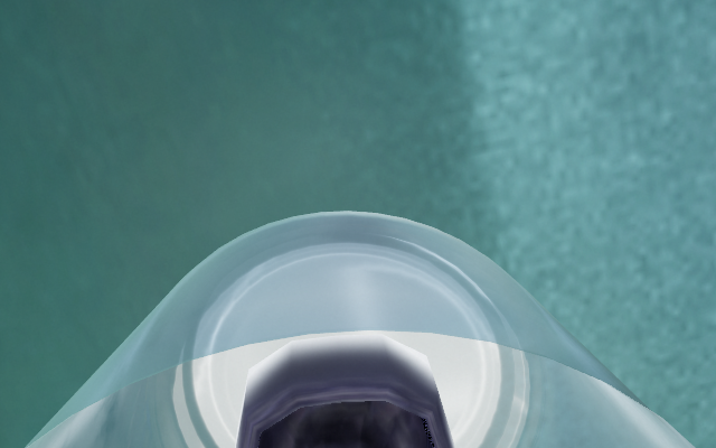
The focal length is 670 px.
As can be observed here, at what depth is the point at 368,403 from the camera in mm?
100

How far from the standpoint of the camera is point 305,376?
8.9 centimetres

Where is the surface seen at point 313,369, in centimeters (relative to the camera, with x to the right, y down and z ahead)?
(-0.6, 1.9, 9.0)

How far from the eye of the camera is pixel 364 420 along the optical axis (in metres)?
0.10

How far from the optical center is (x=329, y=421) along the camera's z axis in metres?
0.10

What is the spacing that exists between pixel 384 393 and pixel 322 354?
0.01m

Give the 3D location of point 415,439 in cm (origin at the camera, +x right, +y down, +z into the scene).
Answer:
(0.9, 3.3, 10.3)

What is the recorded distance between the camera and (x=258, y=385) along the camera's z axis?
0.302 ft

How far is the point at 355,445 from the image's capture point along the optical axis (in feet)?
0.33

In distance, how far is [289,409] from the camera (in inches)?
3.47

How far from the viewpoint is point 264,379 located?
9.3 centimetres

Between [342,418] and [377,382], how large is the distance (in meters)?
0.01

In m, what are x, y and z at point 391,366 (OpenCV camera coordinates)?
(0.004, 0.019, 0.090)

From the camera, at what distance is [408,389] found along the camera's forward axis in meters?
0.09
